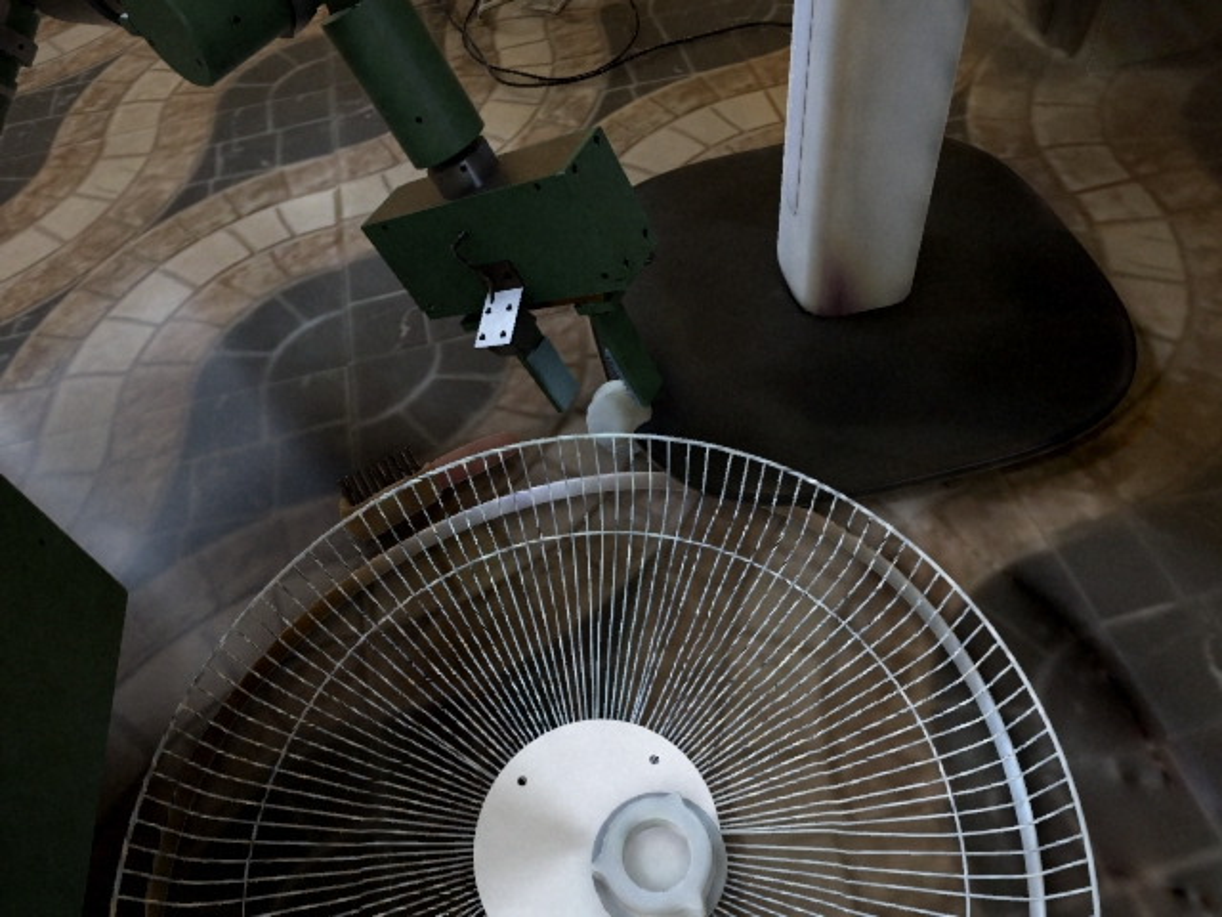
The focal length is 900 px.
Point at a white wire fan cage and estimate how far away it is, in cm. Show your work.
Position in the image: (552, 856)
Endpoints: (197, 675), (1025, 675)
Span in pixels = 1025 − 197 = 828 px
Real span ≈ 42.6 cm
Depth = focal length × real span ÷ span in pixels = 900 × 42.6 ÷ 828 = 46.3 cm
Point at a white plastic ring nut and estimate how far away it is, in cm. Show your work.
Position in the image: (692, 893)
Endpoints: (591, 853), (725, 853)
Span in pixels = 725 − 591 = 134 px
Real span ≈ 6.5 cm
Depth = focal length × real span ÷ span in pixels = 900 × 6.5 ÷ 134 = 43.7 cm
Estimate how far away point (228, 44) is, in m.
0.373
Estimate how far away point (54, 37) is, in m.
1.050
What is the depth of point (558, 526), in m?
0.570
